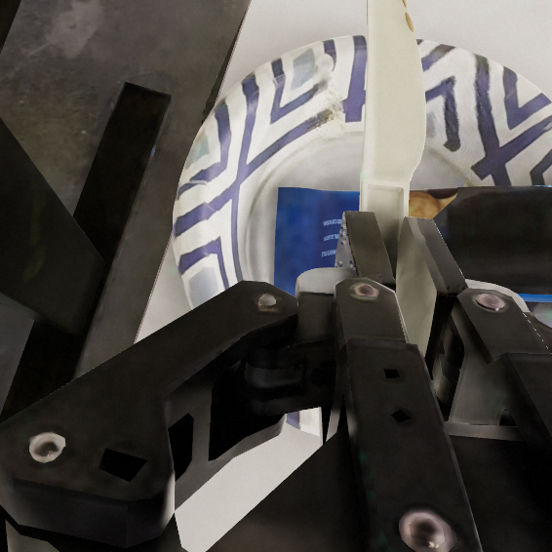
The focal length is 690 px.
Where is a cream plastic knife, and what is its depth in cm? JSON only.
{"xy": [396, 89], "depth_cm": 18.1}
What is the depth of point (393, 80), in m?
0.18
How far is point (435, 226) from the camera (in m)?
0.16
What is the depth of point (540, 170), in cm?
25.0
